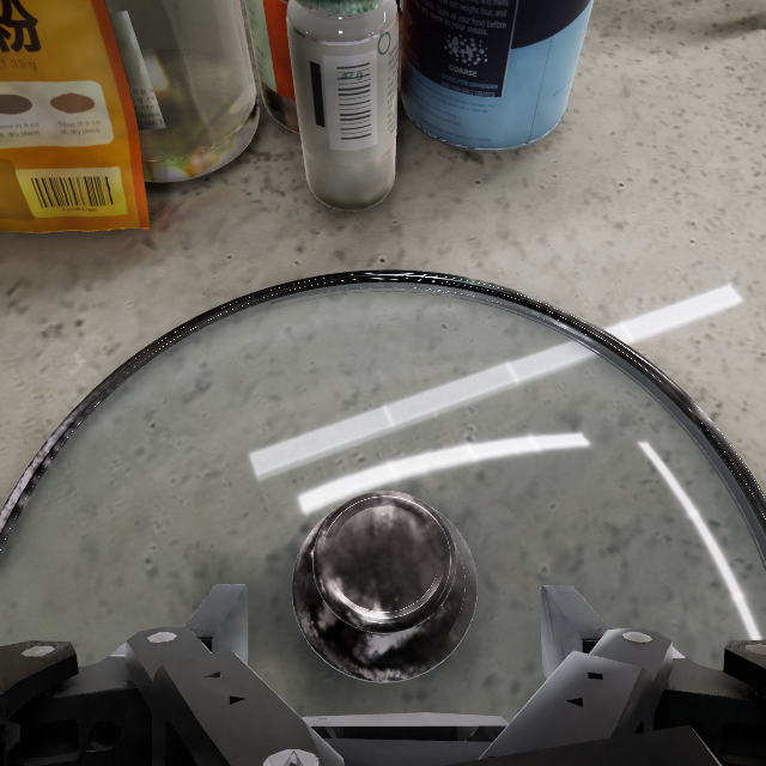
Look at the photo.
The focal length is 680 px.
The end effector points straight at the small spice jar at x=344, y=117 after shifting 18 mm left and 162 mm up.
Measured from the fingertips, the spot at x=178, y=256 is 193 mm away.
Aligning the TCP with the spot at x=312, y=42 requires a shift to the left.
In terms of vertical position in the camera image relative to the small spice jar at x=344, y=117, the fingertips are further down.
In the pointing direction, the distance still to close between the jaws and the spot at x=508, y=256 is 123 mm.
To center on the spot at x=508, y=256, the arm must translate right.
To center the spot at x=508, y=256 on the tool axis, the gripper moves 51 mm right and 116 mm up.
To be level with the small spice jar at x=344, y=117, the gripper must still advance 88 mm.
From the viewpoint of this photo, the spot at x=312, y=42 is 240 mm away.
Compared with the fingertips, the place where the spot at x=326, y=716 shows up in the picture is lower.
